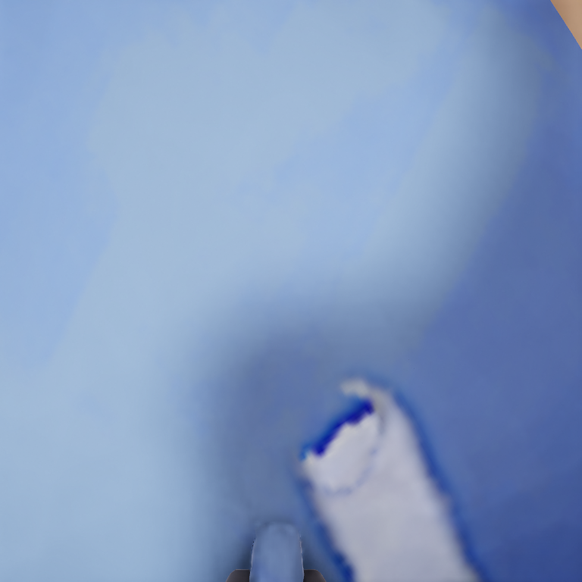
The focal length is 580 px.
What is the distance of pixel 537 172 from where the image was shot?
12.1cm

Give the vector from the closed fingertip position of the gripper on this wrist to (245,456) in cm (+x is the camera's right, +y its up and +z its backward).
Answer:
(-0.5, 2.5, -0.1)

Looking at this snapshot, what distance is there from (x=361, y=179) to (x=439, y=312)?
0.03 meters

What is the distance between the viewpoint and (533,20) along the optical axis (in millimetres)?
133

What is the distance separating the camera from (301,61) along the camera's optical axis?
11.7 centimetres

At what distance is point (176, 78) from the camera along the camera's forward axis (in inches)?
4.51

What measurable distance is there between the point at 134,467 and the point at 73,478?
0.034 ft

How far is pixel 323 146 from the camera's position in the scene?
0.380 feet

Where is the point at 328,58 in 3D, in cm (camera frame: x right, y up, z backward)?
(0.8, 4.7, -11.8)

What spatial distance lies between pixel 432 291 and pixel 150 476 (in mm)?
64

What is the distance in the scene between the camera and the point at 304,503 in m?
0.10

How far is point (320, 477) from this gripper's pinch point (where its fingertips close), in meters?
0.02

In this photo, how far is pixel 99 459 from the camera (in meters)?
0.10

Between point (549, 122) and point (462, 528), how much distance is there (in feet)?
0.28

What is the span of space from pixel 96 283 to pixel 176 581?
56 mm

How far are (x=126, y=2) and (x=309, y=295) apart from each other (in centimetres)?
7.1

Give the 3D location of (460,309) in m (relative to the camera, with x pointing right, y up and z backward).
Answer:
(0.034, -0.004, -0.116)

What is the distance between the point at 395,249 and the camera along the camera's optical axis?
11.7 cm

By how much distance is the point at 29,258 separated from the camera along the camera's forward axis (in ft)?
0.34

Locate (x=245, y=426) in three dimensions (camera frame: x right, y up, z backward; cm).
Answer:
(-0.8, -2.5, -10.5)

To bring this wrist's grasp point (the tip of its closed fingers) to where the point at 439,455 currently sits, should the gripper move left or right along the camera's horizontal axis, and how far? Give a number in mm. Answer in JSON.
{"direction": "right", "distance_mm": 31}
